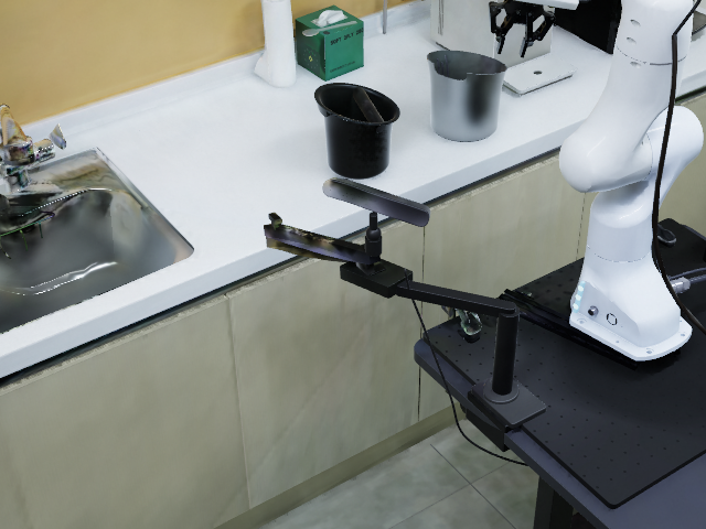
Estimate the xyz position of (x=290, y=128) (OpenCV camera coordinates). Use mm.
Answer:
(-136, -296, 2547)

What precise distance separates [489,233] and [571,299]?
491mm

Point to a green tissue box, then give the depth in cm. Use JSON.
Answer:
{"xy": [341, 44], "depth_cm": 268.1}

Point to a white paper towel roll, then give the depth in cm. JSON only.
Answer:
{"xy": [279, 51], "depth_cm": 262.7}

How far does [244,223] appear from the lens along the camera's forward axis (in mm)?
2270

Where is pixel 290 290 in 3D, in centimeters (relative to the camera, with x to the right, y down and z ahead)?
(-12.4, 5.1, 232.1)

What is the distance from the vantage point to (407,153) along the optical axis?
2.460 m

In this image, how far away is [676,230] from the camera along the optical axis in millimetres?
2377

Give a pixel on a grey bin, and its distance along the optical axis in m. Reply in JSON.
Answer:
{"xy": [460, 75], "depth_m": 2.555}

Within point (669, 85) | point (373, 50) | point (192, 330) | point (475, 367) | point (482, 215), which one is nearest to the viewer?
point (669, 85)

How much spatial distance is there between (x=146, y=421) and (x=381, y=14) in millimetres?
1192

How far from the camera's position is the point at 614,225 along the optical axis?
1.962m

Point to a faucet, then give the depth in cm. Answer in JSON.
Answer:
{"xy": [18, 149], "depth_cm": 207.4}

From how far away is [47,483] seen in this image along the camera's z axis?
2207mm

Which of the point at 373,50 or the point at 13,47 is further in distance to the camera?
the point at 373,50

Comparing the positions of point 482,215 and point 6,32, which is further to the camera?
point 482,215

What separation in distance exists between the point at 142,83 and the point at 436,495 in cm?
119.4

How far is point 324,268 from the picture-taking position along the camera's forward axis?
2.346m

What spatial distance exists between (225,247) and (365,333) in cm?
45.3

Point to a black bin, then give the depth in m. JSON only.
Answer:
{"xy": [370, 109], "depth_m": 2.330}

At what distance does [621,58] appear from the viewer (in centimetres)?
179.0

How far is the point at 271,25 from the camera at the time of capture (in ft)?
8.493
